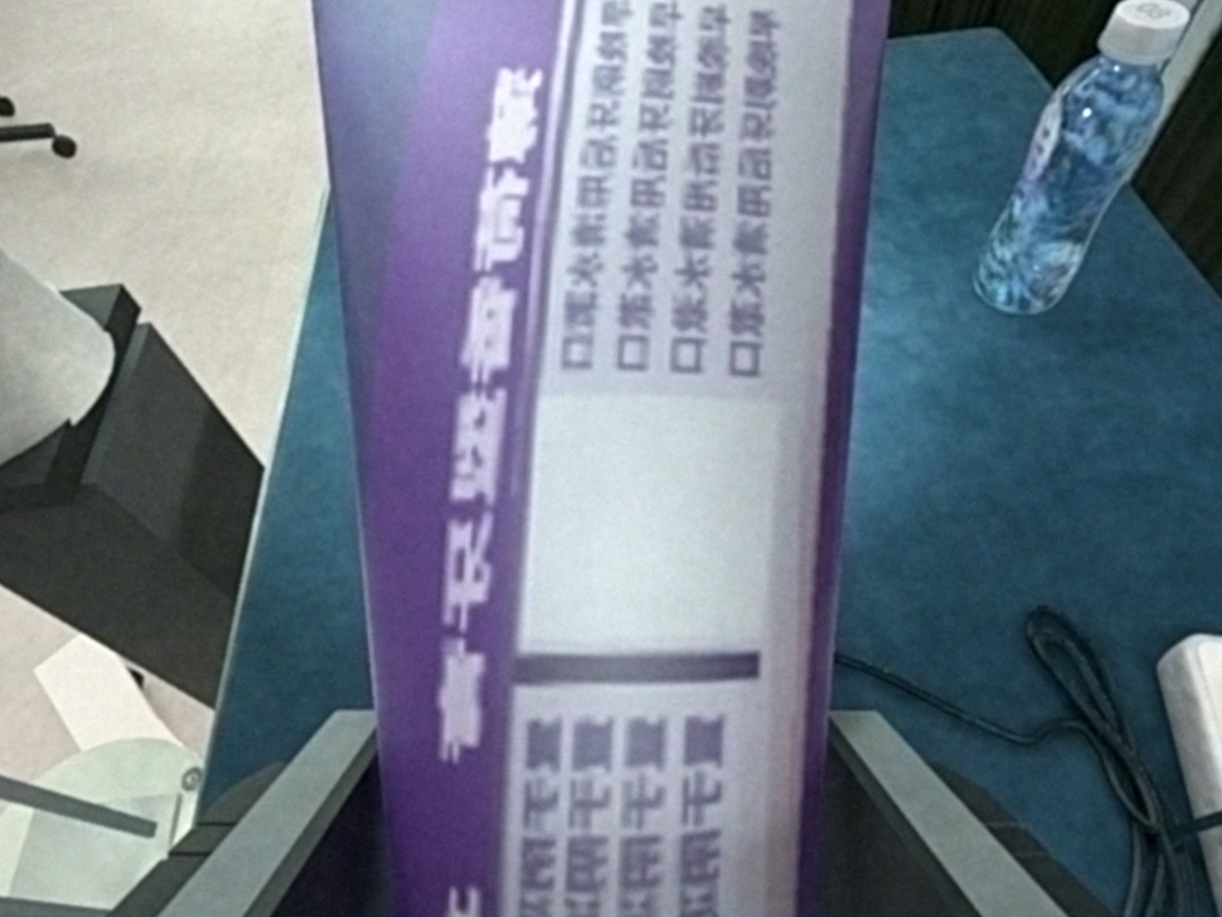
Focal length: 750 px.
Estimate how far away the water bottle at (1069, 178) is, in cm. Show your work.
Real size ≈ 14.7 cm
Opposite edges: (1004, 310), (1128, 63)
Size in pixels = √((1128 - 1004)² + (310 - 63)²) = 276 px
Depth = focal length · real size / size in pixels = 750 · 14.7 / 276 = 39.9 cm
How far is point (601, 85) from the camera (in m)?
0.067
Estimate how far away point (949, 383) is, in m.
0.455
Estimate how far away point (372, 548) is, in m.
0.064
